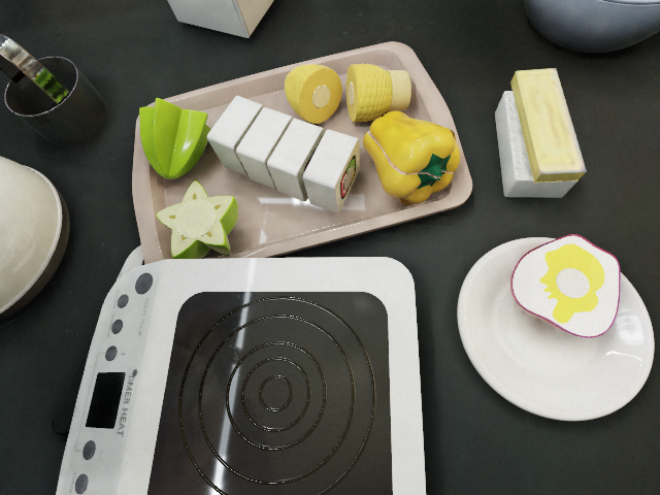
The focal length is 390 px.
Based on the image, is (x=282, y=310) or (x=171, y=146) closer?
(x=282, y=310)

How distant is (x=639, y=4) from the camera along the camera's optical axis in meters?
0.238

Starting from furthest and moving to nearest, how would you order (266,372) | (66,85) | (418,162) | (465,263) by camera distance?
(66,85) > (465,263) > (418,162) > (266,372)

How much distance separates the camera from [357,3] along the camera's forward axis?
0.336 m

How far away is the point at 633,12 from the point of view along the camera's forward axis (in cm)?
24.3

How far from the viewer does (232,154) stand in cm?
25.2

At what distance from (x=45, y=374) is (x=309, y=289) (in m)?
0.176

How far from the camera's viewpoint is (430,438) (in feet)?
0.684

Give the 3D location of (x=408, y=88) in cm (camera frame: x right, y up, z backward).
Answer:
(5.3, 10.8, -26.4)

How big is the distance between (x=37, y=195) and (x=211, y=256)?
0.393 ft

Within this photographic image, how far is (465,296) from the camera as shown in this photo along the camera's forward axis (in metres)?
0.224

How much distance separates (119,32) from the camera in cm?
34.9

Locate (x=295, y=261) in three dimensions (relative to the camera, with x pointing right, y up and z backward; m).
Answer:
(-0.019, -0.008, -0.216)

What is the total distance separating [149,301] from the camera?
21.7 cm

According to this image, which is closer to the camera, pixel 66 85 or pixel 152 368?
pixel 152 368

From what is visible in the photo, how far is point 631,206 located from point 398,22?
0.733 feet

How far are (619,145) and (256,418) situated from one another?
11.26 inches
